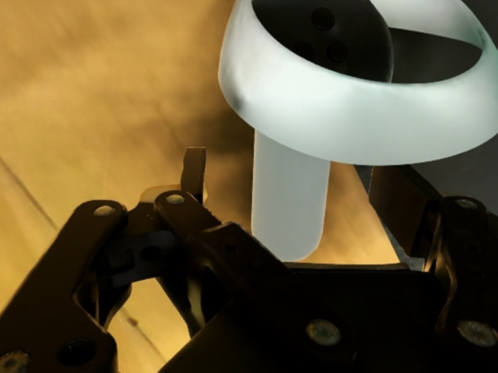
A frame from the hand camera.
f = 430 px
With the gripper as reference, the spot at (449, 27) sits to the right.
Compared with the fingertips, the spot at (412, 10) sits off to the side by 0.05 m to the right.
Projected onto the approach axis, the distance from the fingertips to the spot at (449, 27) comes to 0.01 m.
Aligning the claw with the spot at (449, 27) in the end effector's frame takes 0.06 m to the right and 0.05 m up.
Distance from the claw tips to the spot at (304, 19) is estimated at 0.05 m.
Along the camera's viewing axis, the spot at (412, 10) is 0.16 m out.
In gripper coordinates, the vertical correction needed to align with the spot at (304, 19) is 0.05 m up.
